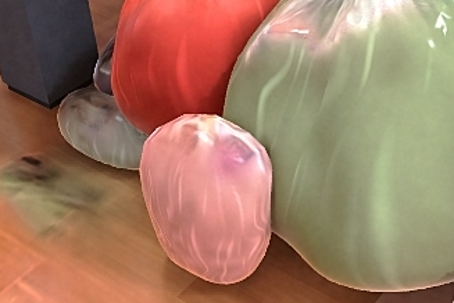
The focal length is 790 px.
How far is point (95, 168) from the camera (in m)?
1.36
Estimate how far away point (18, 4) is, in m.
1.36
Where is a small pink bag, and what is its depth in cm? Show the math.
Location: (215, 199)
Opposite edges: (144, 198), (270, 198)
Span in pixels = 270 - 144 = 126 px
Physical span ~ 17.6 cm
Depth = focal length * physical span / span in pixels = 790 * 17.6 / 126 = 110.3 cm
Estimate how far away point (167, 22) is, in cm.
112.5
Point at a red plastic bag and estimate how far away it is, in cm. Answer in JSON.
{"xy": [217, 17], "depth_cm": 112.5}
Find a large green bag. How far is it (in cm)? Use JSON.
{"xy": [374, 34], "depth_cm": 97.1}
